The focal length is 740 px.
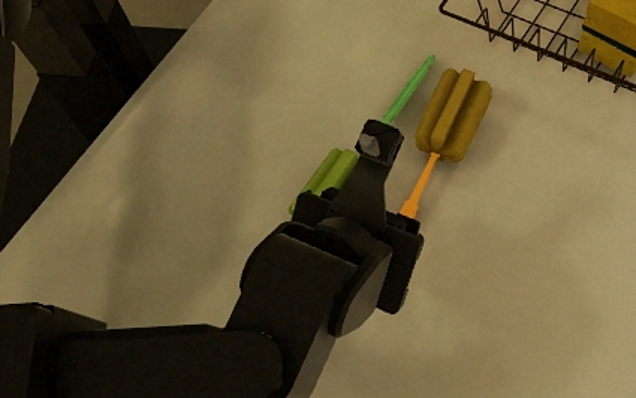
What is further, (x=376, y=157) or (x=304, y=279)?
(x=376, y=157)

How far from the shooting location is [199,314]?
71.1cm

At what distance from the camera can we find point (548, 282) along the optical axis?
68.0 cm

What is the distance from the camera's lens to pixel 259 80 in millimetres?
828

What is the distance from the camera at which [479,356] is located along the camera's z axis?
2.159 ft

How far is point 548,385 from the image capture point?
2.098 ft

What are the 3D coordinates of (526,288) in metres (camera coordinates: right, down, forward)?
(0.191, 0.082, 0.681)

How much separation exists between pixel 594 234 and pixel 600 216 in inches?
0.79

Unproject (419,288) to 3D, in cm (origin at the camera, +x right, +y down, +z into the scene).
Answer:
(9.6, 8.3, 69.4)

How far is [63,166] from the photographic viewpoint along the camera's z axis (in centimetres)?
139.9

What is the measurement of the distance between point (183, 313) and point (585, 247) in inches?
15.22

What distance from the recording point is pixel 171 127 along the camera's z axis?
2.672 ft

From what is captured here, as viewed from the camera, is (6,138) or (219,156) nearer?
(6,138)

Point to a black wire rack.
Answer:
[555,56]

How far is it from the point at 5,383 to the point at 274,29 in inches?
20.92

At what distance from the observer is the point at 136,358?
46.2cm

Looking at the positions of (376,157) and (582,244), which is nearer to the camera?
(376,157)

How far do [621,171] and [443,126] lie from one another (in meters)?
0.18

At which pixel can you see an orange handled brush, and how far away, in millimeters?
[470,99], 724 millimeters
